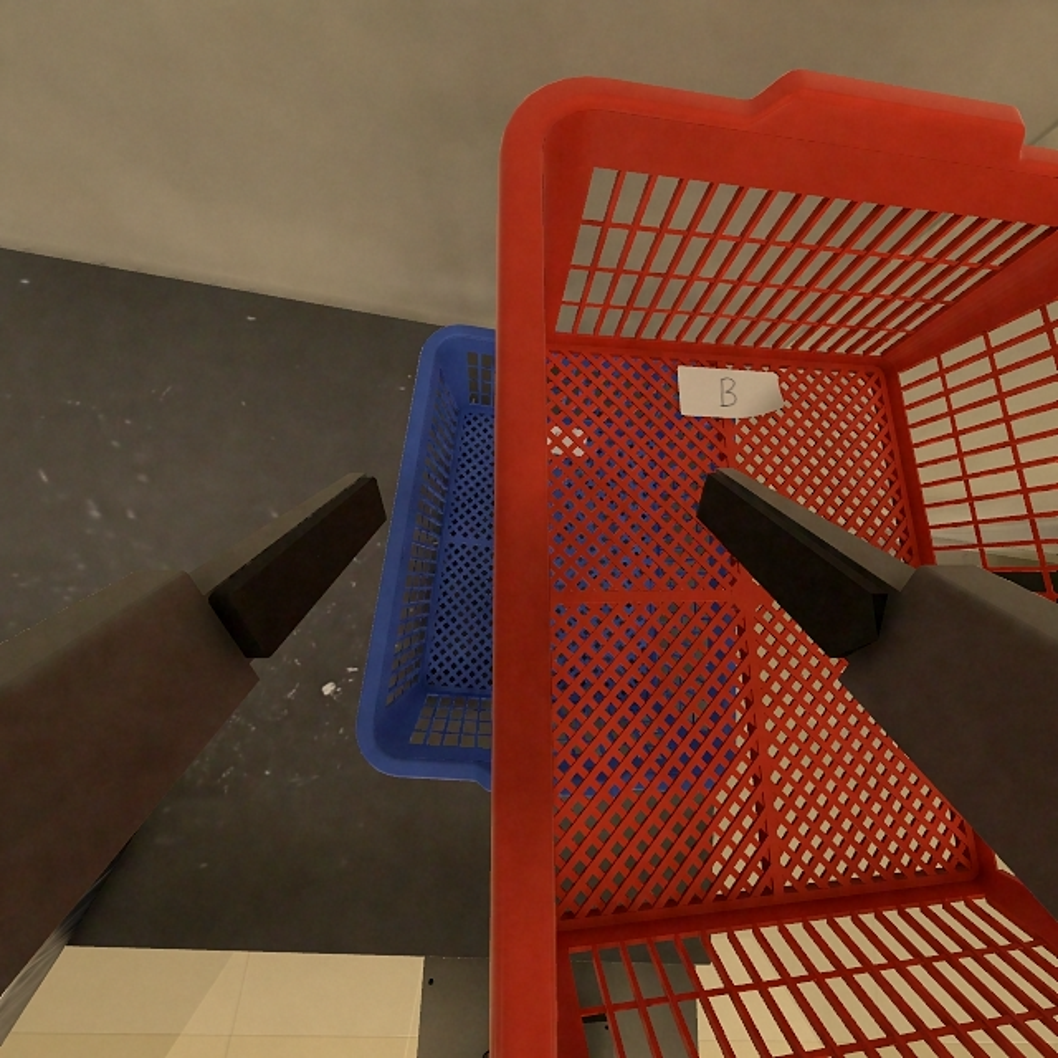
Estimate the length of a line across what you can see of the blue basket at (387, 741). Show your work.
Actual span ≈ 32.1 cm
Edges: (423, 778), (427, 339)
Span in pixels = sqrt((427 - 423)^2 + (778 - 339)^2) = 439 px
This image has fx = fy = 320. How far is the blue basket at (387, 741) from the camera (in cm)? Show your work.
Depth = focal length * actual span / span in pixels = 320 * 32.1 / 439 = 23.4 cm
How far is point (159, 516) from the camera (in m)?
0.310
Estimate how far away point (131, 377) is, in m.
0.327
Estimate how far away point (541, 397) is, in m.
0.083
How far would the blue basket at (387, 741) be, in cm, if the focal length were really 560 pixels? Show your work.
Depth = focal length * actual span / span in pixels = 560 * 32.1 / 439 = 40.9 cm
